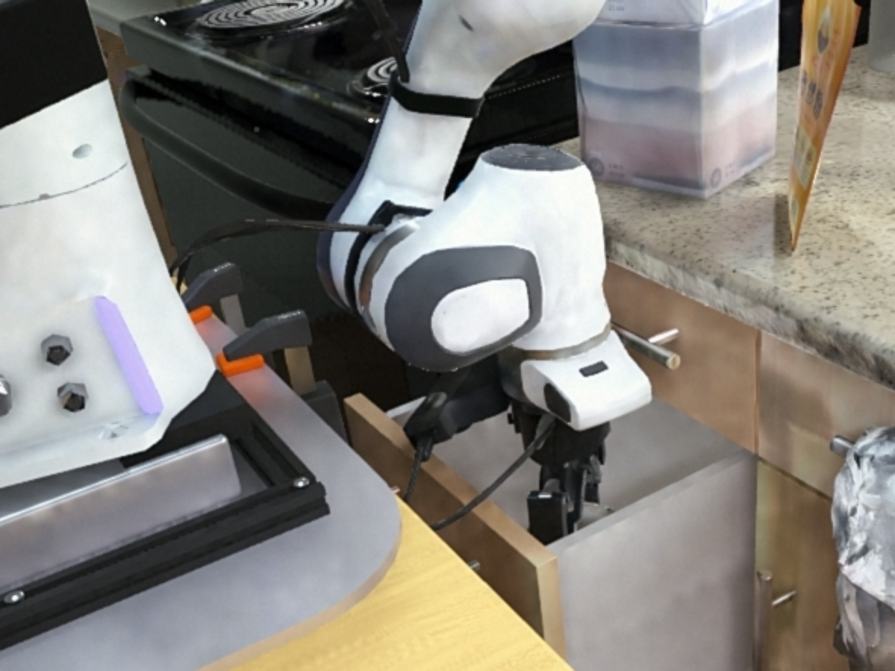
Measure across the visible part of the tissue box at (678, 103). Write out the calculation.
Real span ≈ 15.9 cm
Edge pixels: (578, 111), (776, 96)
Apparent span = √((776 - 578)² + (111 - 96)²) = 199 px
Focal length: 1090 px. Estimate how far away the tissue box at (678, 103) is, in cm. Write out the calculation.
Distance from the camera = focal length × real span / apparent span = 1090 × 15.9 / 199 = 87.1 cm
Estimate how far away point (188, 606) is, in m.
0.591
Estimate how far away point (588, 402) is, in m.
0.754
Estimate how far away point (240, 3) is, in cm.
146.8
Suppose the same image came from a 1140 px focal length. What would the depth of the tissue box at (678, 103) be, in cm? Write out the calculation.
Distance from the camera = focal length × real span / apparent span = 1140 × 15.9 / 199 = 91.1 cm
